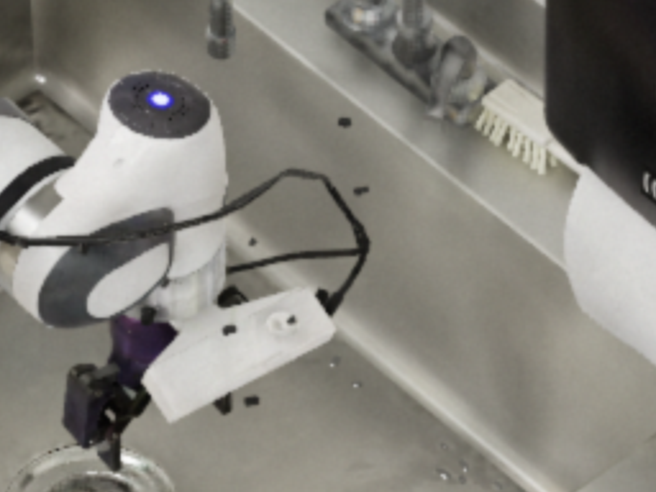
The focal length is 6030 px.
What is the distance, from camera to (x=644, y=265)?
4205 millimetres

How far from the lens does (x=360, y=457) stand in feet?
15.332

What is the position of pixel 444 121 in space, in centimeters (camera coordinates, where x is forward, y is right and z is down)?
(457.3, 8.8, -9.4)

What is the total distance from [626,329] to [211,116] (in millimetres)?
436

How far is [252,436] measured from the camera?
469.3 cm

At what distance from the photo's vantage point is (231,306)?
418.7cm

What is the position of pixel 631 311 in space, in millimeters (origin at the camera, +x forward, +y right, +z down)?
(4246, 213, 46)

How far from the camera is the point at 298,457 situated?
4.677 metres

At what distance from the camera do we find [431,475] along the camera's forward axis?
4.658 metres

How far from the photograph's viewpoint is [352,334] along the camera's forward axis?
4753 mm

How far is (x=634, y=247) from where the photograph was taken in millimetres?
4206

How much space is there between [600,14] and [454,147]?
480mm

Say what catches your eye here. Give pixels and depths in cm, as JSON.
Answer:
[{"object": "faucet", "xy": [390, 32], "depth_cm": 461.3}, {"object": "white dish brush", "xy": [516, 108], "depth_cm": 453.5}]
